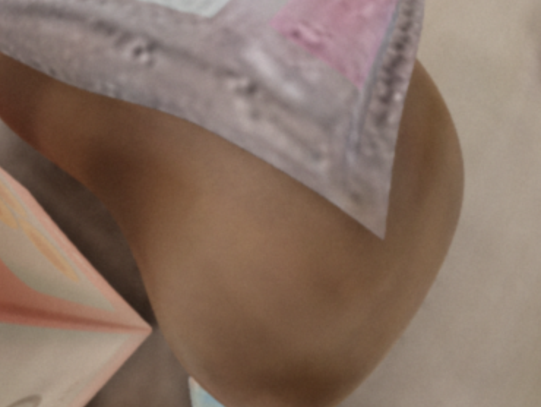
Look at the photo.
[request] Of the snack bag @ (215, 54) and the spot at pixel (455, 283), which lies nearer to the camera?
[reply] the snack bag @ (215, 54)
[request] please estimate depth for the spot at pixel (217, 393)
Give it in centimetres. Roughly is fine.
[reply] about 10 centimetres
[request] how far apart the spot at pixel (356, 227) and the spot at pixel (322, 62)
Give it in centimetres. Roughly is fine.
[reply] about 4 centimetres
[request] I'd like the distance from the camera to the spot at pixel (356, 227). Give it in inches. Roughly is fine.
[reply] about 4 inches
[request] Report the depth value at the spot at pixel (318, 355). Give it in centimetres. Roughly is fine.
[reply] about 9 centimetres
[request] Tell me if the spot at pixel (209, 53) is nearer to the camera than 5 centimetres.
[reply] no
